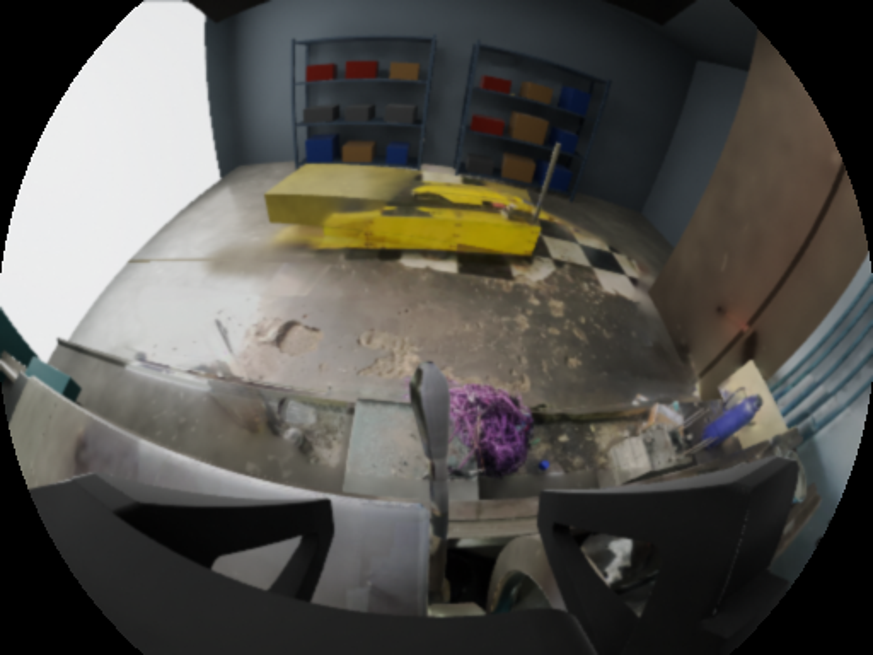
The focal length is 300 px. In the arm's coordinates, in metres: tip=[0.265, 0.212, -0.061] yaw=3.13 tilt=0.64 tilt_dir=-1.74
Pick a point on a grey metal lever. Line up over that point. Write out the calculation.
Grey metal lever: at (430, 427)
Spot straight below the gripper: (425, 527)
Error right in the image ≈ 0.002 m
Error up in the image ≈ 0.052 m
Image right, in the arm's axes = (cos(yaw), sin(yaw)) = (cos(3.13), sin(3.13)) = (-1.000, 0.012)
Image up, in the arm's axes = (-sin(yaw), cos(yaw)) = (-0.012, -1.000)
Move = error right * image right + error up * image up = 0.002 * (-1.000, 0.012) + 0.052 * (-0.012, -1.000) = (-0.003, -0.052) m
New position = tip + move = (0.265, 0.212) + (-0.003, -0.052) = (0.262, 0.160) m
Distance to move = sqrt((-0.003)^2 + (-0.052)^2) = 0.052 m
Lined up before the move (within 0.02 m)? 0.052 >= 0.02, so no
